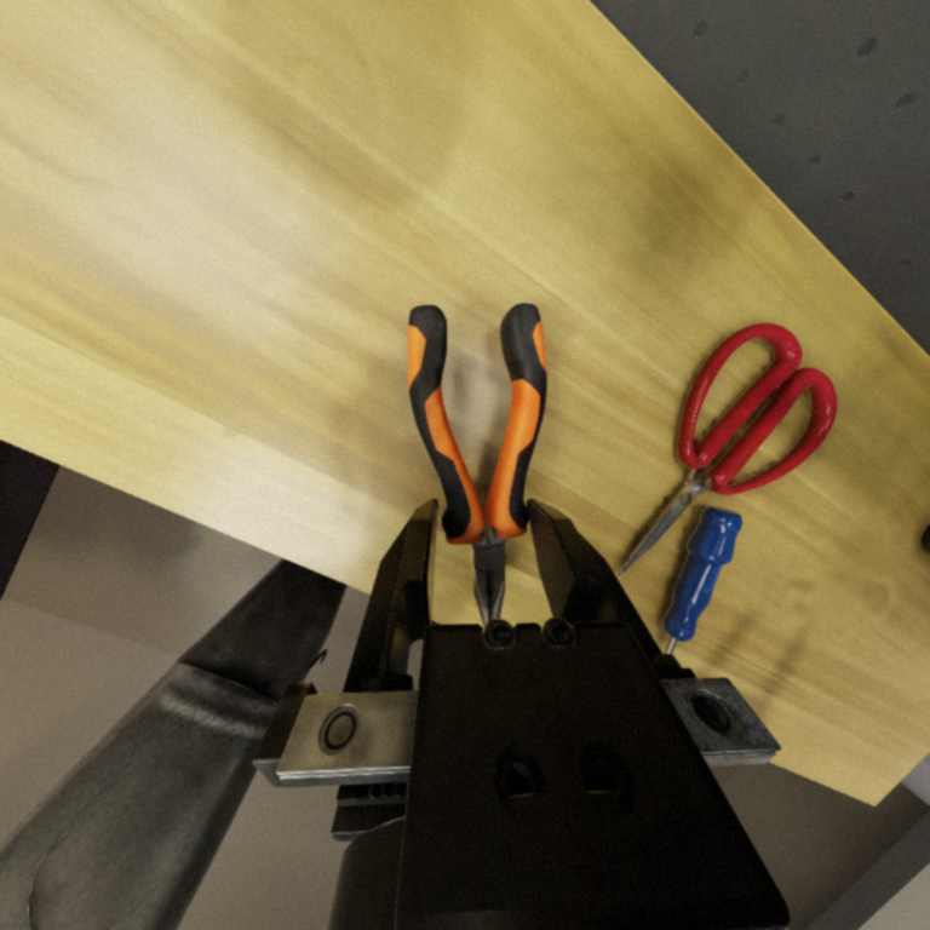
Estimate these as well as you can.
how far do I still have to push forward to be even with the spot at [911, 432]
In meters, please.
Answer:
About 0.058 m.
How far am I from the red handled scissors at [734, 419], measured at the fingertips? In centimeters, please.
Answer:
About 15.1 cm.
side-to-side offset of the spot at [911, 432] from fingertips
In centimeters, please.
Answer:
Right: 28.6 cm.
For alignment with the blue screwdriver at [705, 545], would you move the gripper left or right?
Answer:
Right.
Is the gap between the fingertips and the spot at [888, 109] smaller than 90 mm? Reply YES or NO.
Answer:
NO.
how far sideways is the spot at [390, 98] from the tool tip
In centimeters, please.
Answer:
Left: 3.9 cm.
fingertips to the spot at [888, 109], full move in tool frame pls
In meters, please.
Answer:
Right: 0.152 m, up: 0.145 m, forward: 0.045 m.
